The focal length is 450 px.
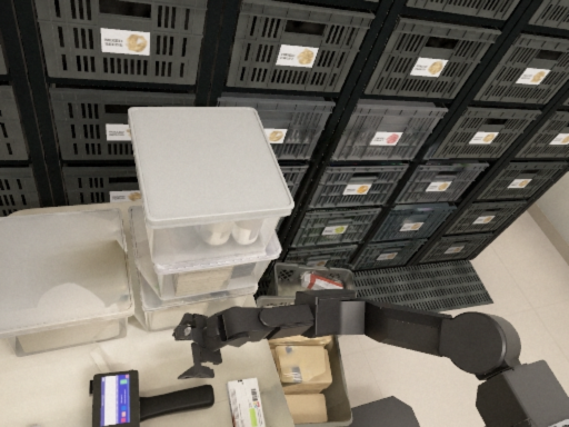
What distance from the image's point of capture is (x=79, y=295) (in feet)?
3.418

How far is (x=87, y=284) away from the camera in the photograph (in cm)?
106.3

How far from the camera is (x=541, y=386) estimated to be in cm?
82.2

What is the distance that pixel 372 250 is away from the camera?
7.586ft

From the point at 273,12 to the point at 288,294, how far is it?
132.1cm

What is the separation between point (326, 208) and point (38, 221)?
3.658 feet

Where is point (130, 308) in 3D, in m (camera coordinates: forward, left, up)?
(1.051, 0.363, -0.224)

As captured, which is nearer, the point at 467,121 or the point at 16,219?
the point at 16,219

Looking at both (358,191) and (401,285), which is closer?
(358,191)

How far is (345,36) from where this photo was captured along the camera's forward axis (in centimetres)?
122.3

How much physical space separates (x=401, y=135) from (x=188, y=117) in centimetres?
89.8

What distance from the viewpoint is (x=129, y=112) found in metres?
0.959

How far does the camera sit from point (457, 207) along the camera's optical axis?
85.97 inches

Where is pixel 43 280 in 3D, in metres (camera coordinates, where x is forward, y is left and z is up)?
(1.041, 0.562, -0.157)

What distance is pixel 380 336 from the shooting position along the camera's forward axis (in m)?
1.056

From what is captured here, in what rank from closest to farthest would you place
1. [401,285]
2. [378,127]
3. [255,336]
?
[255,336]
[378,127]
[401,285]

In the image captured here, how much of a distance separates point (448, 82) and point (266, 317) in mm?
1009
